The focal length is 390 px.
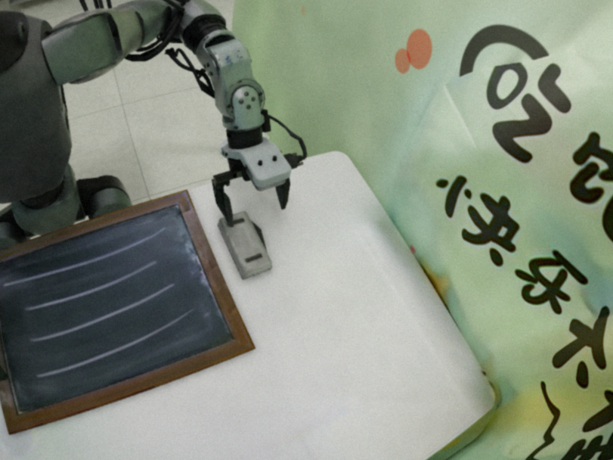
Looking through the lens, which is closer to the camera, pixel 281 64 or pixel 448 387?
pixel 448 387

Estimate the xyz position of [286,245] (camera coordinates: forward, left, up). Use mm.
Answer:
(648, 34, -26)

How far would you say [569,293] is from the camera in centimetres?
41.3

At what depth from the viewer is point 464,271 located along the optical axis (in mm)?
576

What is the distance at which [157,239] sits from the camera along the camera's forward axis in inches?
23.51

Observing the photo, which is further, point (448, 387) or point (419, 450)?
point (448, 387)

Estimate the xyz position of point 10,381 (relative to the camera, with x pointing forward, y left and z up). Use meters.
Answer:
(0.422, 0.432, -0.221)

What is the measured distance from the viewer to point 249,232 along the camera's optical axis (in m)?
0.61

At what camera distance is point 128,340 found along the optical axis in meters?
0.51

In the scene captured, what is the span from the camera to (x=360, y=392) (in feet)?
1.79

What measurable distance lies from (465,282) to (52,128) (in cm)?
63.3

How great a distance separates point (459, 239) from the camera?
0.55m

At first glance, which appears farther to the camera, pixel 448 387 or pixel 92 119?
pixel 92 119

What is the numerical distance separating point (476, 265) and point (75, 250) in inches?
24.81

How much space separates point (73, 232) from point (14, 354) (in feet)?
0.73

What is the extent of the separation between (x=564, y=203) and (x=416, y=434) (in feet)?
1.30

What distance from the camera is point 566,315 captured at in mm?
428
